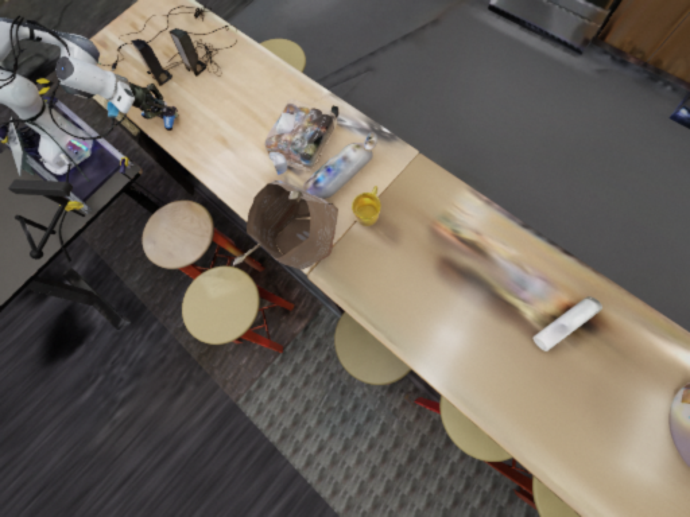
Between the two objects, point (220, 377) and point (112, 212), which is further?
point (112, 212)

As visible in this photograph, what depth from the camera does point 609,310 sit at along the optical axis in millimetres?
1049

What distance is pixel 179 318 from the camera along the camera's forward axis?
2172 mm

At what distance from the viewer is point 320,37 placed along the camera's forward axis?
9.106 ft

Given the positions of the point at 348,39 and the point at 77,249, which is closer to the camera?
the point at 77,249

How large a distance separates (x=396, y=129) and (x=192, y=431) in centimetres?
226.6

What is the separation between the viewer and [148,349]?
2.129m

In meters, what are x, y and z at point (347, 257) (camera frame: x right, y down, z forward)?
(0.007, -0.002, 1.174)

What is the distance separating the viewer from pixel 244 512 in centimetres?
182.7

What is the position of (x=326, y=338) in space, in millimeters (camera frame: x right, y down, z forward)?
(-106, 466, 2061)

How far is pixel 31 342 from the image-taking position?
2204mm

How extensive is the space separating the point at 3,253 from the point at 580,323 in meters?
2.104

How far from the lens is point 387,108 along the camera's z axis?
2.518 meters

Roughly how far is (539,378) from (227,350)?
166.2cm

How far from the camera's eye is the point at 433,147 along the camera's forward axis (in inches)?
94.10

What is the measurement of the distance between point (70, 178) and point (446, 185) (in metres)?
1.542

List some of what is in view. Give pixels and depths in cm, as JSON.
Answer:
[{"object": "packaged baked goods", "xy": [303, 140], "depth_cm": 122.2}, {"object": "large brown bag", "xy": [305, 236], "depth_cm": 121.4}, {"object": "stool", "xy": [177, 236], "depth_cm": 160.6}]

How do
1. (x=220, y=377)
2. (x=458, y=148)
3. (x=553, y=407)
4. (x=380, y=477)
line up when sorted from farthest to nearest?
1. (x=458, y=148)
2. (x=220, y=377)
3. (x=380, y=477)
4. (x=553, y=407)
